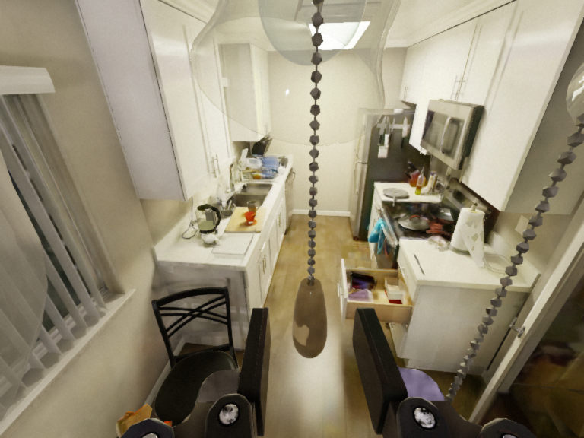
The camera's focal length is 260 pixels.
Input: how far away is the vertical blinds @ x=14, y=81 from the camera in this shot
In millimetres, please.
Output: 893 millimeters.
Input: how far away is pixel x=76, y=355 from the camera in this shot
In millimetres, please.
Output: 1201 millimeters.
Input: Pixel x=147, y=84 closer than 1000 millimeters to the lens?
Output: No.
